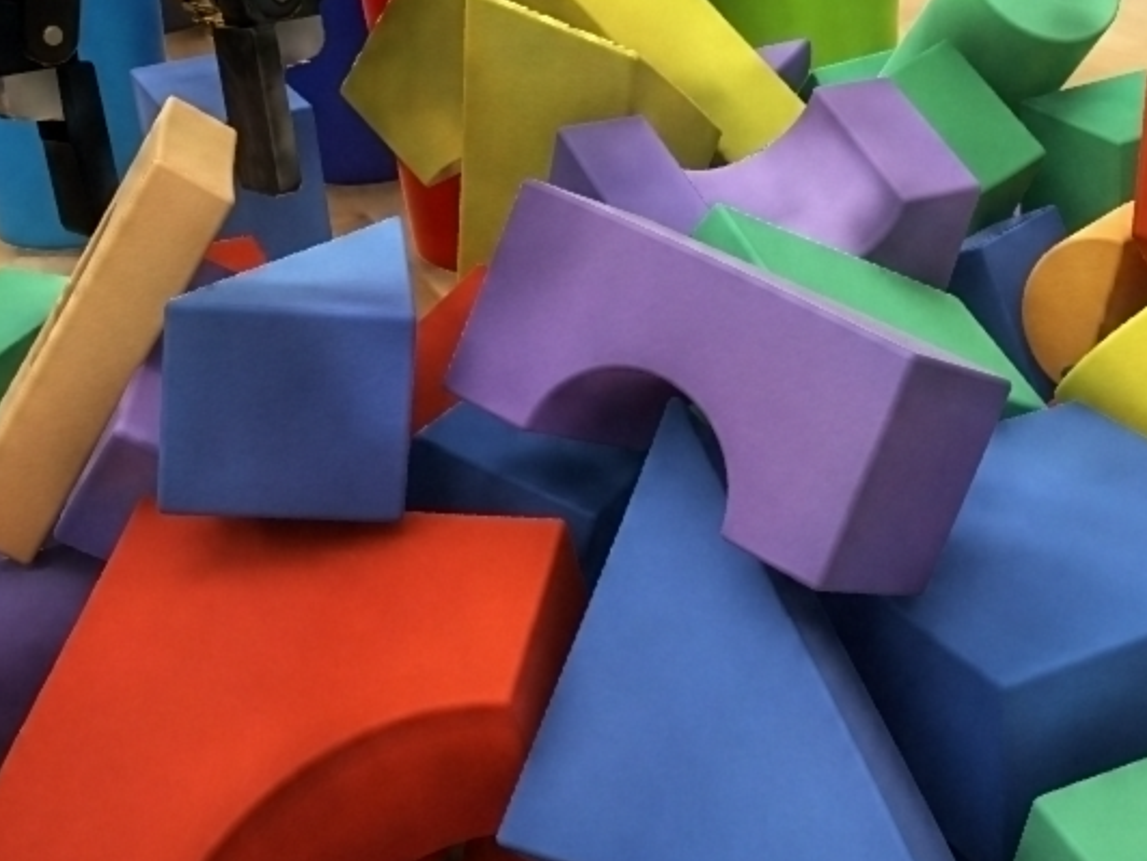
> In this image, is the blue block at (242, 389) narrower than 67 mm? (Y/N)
Y
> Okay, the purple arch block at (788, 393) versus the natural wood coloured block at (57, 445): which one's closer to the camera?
The purple arch block
